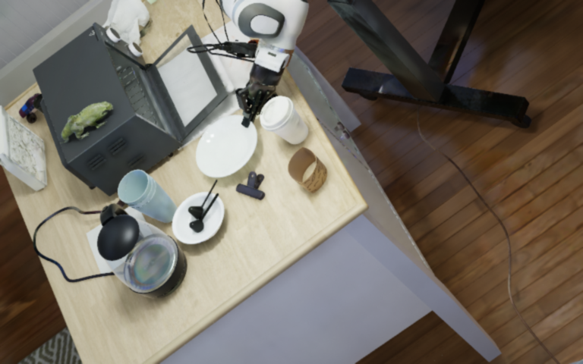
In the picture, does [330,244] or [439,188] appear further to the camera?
[439,188]

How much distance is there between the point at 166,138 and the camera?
438.8 cm

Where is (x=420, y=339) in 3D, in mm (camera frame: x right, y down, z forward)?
(359, 439, 4921)

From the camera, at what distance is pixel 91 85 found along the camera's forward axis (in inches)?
173.75

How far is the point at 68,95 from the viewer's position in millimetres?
4437

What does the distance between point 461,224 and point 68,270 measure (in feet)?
3.94

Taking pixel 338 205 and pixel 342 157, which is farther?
pixel 342 157

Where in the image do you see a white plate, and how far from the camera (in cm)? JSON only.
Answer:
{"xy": [235, 139], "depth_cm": 433.3}

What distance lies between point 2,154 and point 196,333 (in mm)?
752

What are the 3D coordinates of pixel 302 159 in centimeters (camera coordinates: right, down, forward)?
(2.6, -5.3, 419.5)

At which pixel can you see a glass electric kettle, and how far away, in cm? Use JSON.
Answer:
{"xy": [149, 261], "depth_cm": 414.2}

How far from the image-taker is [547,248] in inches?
191.09

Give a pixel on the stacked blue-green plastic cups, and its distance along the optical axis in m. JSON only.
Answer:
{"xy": [162, 201], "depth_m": 4.284}

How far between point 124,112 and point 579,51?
4.883 ft

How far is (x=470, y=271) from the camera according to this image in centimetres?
494.3

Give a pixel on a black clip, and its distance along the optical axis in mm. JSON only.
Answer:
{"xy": [253, 183], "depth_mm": 4249}

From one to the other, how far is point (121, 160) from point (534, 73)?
4.548ft

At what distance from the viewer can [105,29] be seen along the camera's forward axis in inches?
178.79

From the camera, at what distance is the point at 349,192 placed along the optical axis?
4121 millimetres

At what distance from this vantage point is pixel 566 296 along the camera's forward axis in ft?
15.60

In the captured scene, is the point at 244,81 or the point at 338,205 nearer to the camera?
the point at 338,205
